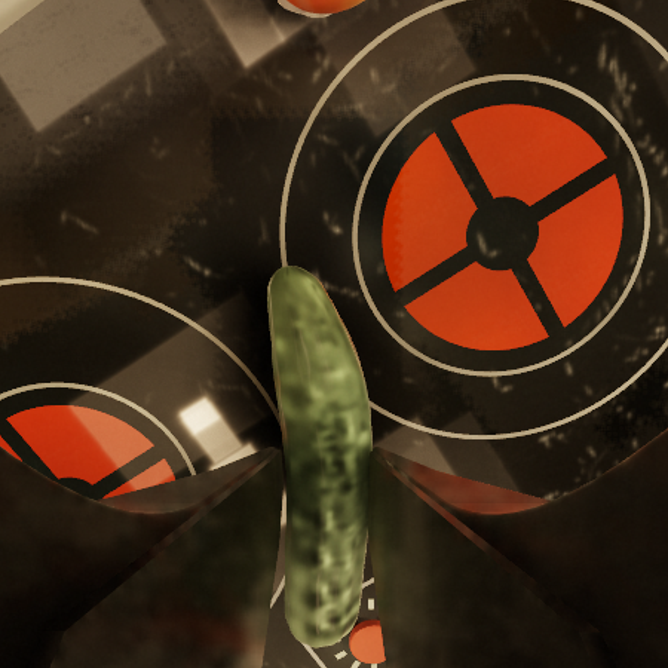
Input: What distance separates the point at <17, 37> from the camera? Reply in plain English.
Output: It's about 4.2 in away.
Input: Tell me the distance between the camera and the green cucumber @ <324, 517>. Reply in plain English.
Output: I'd say 4.1 in.
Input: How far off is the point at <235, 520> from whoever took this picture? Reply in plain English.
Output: Depth: 2.5 in.
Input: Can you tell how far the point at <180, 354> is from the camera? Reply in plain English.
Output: Its depth is about 4.8 in.
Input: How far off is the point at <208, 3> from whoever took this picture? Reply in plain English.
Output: About 4.2 in from the camera.
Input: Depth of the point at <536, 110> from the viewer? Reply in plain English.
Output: Around 4.4 in.
